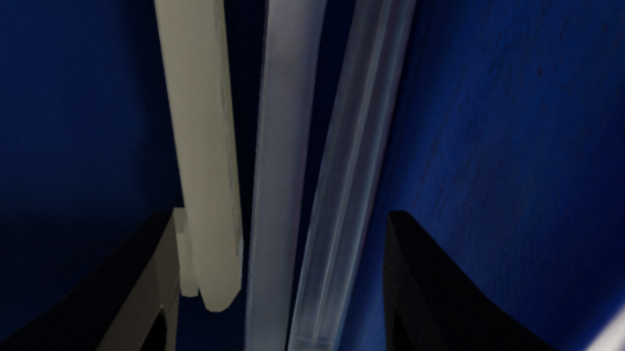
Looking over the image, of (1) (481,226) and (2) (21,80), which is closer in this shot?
(1) (481,226)

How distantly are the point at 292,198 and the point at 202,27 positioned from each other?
6.2 cm

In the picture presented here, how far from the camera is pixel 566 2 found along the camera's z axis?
137 millimetres

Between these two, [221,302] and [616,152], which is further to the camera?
[221,302]

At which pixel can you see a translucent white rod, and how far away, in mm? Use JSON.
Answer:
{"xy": [287, 36], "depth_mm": 176}

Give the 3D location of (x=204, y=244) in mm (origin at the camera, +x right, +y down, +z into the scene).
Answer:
(-31, 19, 236)

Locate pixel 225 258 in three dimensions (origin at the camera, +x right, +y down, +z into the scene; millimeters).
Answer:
(-25, 24, 242)

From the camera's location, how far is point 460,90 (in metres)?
0.186

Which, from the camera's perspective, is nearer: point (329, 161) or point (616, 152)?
point (616, 152)

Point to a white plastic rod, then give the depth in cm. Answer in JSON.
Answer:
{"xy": [198, 70], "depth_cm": 18.3}

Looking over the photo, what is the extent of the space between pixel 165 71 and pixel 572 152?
9.0cm

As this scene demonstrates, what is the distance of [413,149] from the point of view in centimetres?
21.6

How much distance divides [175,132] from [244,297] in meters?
0.110

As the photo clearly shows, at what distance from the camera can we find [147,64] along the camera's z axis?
20.5 centimetres

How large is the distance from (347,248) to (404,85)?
59mm

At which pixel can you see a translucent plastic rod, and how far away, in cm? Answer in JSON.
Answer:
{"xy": [368, 95], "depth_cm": 19.2}

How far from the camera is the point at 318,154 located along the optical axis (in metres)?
0.233

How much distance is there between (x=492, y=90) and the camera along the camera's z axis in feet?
0.549

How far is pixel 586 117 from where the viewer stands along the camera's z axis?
13.0 centimetres

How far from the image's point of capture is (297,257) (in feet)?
0.898
